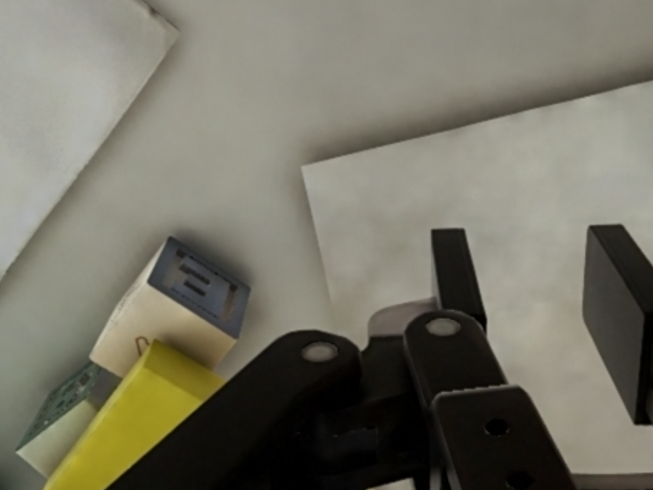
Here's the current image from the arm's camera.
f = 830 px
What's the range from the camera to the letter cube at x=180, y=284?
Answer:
240 millimeters.
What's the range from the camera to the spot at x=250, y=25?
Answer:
230 millimeters.
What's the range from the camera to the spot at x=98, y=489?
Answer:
241 millimeters.
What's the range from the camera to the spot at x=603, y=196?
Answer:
245 millimeters.
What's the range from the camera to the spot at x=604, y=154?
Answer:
238 millimeters.
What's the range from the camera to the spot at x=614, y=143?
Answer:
236 millimeters.
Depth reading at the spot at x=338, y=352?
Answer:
121 millimeters.
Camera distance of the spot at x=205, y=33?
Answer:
231 millimeters.
